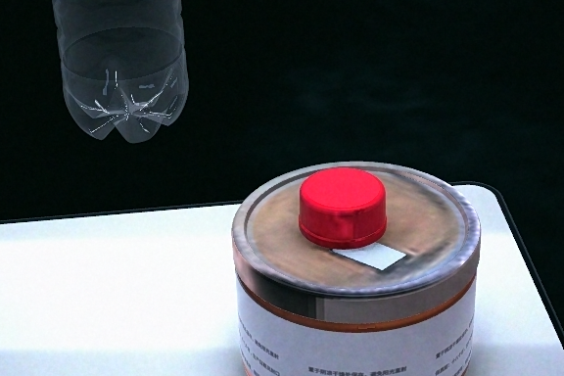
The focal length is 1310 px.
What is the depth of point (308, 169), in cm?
48.4
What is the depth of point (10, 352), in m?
0.49
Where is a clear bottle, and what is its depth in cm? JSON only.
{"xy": [99, 43], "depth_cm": 59.4}
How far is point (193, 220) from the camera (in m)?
0.56
